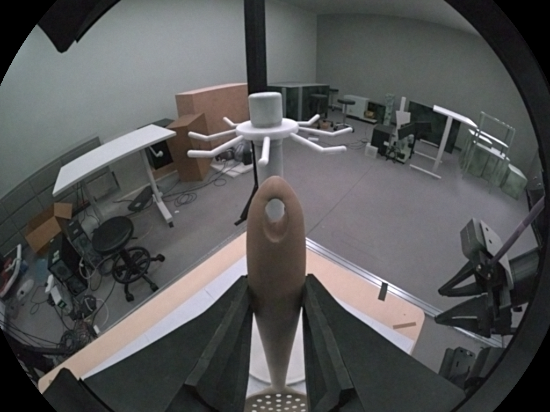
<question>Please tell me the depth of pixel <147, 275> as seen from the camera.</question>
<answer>1225 mm</answer>
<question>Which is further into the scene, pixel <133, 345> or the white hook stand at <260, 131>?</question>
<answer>pixel <133, 345></answer>
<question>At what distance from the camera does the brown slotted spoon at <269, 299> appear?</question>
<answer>76 mm</answer>
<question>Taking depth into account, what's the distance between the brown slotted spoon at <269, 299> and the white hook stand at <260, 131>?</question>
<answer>89 mm</answer>
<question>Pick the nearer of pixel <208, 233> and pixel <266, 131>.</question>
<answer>pixel <266, 131></answer>
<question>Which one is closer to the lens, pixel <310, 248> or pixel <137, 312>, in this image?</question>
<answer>pixel <137, 312></answer>
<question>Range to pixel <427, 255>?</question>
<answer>1309 mm</answer>
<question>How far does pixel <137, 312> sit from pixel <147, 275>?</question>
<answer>985 mm</answer>
